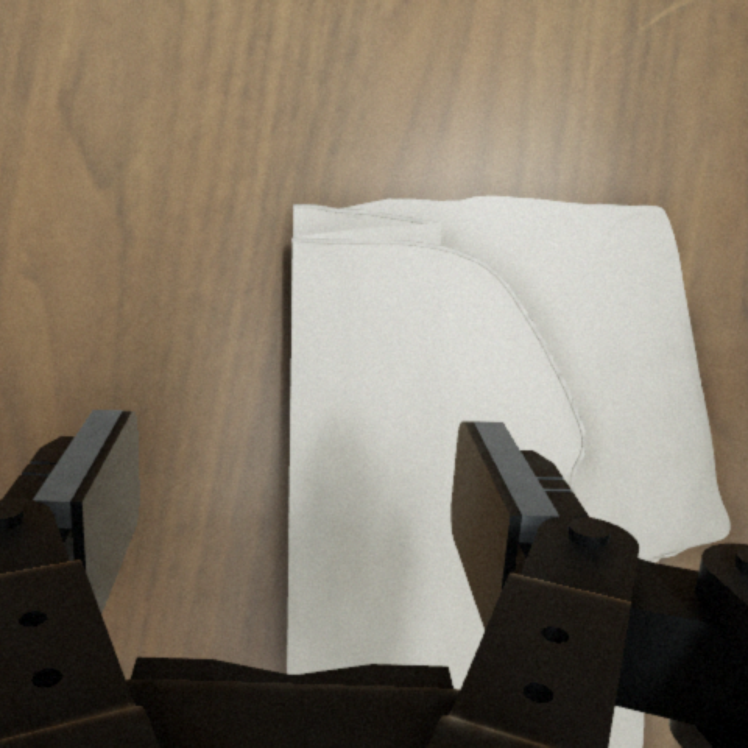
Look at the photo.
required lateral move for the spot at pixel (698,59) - Right
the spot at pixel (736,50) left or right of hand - Right
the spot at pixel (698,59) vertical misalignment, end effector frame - Up 6.9 cm
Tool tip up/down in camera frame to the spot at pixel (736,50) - Up
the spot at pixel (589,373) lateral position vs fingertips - Right 7.6 cm
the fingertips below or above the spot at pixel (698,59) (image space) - Below
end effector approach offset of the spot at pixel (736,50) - 12.2 cm
